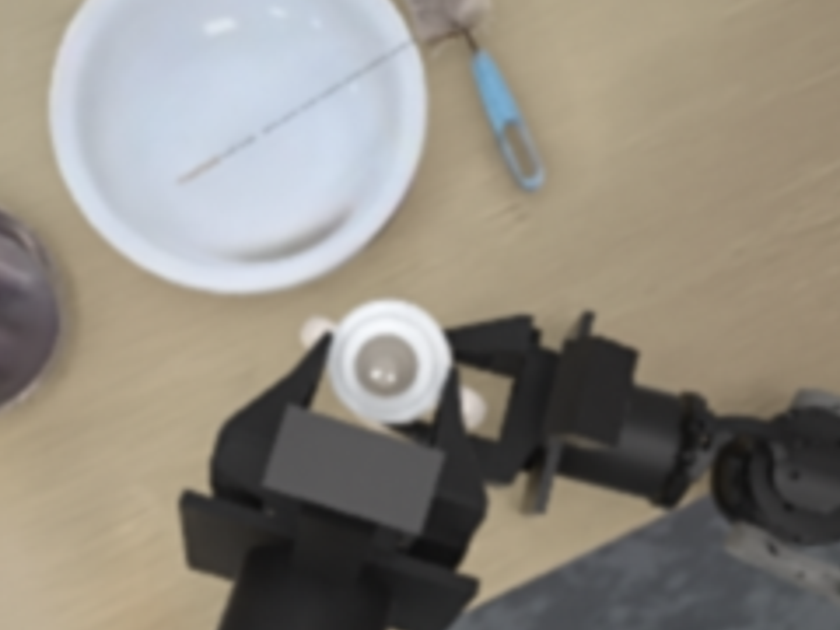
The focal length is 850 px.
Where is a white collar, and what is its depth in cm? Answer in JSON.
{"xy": [390, 320], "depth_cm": 33.7}
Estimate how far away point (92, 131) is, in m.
0.46
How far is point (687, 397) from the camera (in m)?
0.43
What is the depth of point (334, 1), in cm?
46.9
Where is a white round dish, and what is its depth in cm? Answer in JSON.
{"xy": [152, 89], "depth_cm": 49.7}
